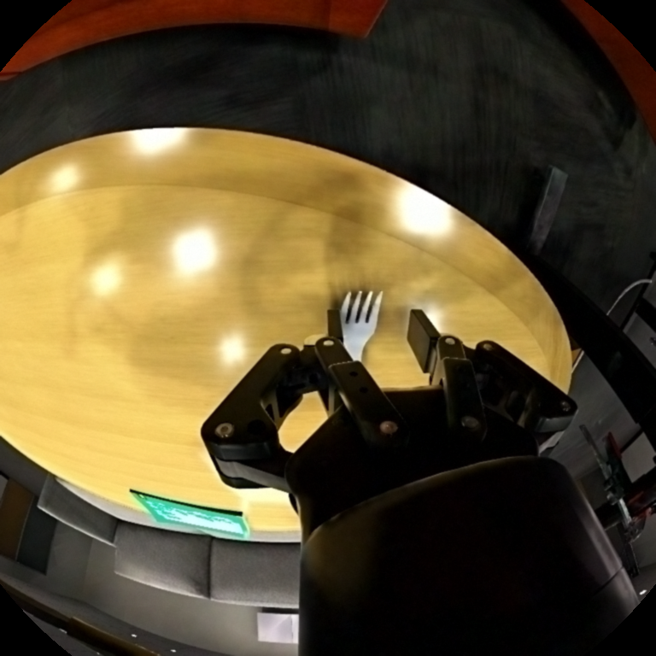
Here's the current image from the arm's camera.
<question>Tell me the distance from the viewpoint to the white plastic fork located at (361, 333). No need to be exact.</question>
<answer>18 cm.</answer>
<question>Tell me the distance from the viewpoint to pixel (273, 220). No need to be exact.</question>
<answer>14 cm.</answer>
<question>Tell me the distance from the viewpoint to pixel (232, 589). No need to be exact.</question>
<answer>95 cm.</answer>
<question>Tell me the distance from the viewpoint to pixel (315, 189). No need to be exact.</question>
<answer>13 cm.</answer>
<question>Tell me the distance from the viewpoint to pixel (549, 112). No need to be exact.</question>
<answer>46 cm.</answer>
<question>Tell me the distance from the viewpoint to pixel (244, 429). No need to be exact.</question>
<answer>8 cm.</answer>
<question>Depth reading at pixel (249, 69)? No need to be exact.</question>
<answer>42 cm.</answer>
